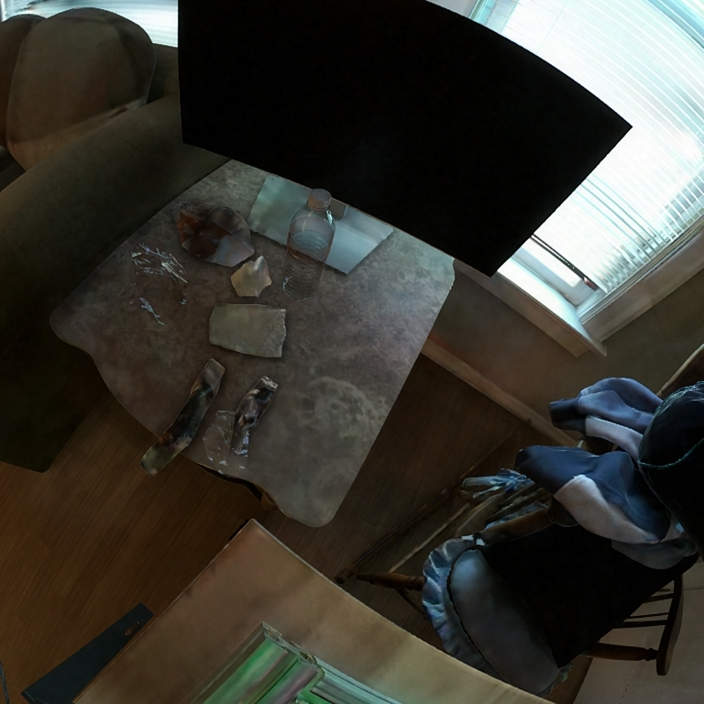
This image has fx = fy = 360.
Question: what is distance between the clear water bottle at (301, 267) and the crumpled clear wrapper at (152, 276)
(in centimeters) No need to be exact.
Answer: Approximately 22cm

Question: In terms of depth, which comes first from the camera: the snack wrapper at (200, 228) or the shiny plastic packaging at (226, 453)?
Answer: The shiny plastic packaging

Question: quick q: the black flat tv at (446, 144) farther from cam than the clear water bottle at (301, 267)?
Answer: No

